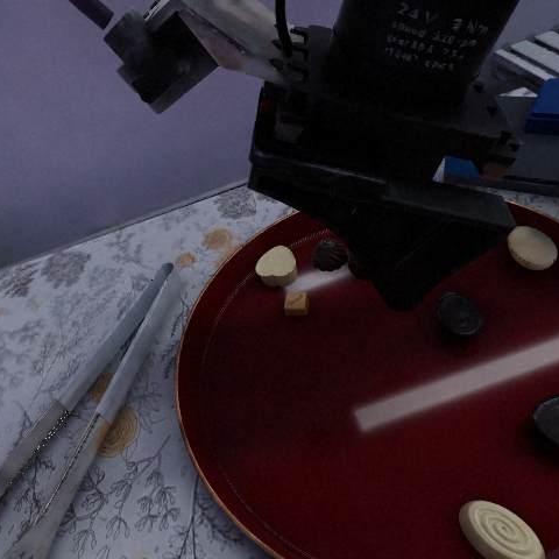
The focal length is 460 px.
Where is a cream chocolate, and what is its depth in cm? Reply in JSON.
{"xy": [483, 524], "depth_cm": 22.8}
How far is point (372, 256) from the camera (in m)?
0.21
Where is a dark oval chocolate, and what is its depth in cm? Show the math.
Pixel: (461, 312)
Edges: (441, 297), (478, 334)
Span in pixels = sqrt((478 - 441)^2 + (334 - 297)^2) = 52 px
True span: about 3.6 cm
Depth = focal length * true span / span in pixels = 460 * 3.6 / 52 = 31.8 cm
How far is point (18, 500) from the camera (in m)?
0.33
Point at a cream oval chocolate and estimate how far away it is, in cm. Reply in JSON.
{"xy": [525, 248], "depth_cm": 32.8}
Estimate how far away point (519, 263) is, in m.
0.33
